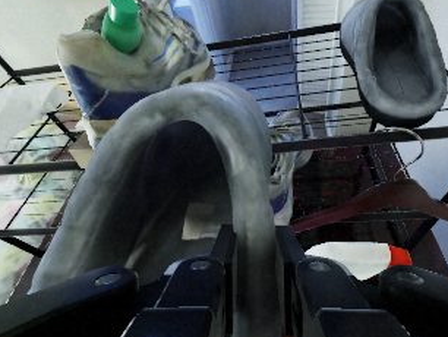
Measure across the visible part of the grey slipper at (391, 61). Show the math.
Physical size ≈ 9.4 cm
Edge pixels: (355, 77), (437, 43)
Size in the image = √((437 - 355)² + (77 - 43)²) = 89 px
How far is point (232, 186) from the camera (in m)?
0.10
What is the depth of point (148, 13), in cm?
26.8
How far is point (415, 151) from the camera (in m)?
1.03
